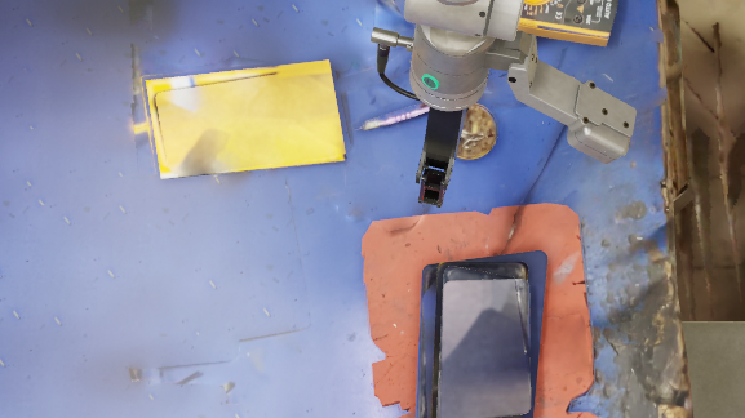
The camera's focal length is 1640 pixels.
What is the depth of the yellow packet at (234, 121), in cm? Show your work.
True size ~ 17.0 cm
Endpoints: (153, 130), (338, 110)
Size in pixels = sqrt((338 - 153)**2 + (130 - 110)**2) = 186 px
Depth = focal length * true size / size in pixels = 1640 * 17.0 / 186 = 149.9 cm
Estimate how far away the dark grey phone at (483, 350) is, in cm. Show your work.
True size ~ 7.7 cm
Endpoints: (441, 350), (530, 350)
Size in pixels = 530 - 441 = 89 px
Depth = focal length * true size / size in pixels = 1640 * 7.7 / 89 = 141.9 cm
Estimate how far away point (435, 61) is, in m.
1.147
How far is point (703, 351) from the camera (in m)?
1.971
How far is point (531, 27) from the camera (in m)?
1.503
